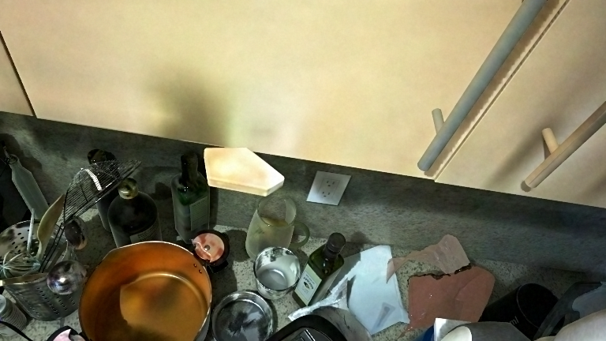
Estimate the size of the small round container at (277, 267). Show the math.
Actual size ≈ 10.8 cm
Edges: (274, 247), (281, 297)
Apparent size = sqrt((281 - 274)^2 + (297 - 247)^2) = 50 px
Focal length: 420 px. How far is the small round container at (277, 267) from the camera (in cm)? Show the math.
Distance from the camera = focal length * actual size / apparent size = 420 * 10.8 / 50 = 90.7 cm
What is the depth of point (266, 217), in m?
0.981
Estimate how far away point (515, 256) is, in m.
1.089
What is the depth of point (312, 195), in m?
0.905
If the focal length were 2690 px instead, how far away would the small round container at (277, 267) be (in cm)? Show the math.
Distance from the camera = focal length * actual size / apparent size = 2690 * 10.8 / 50 = 581.0 cm
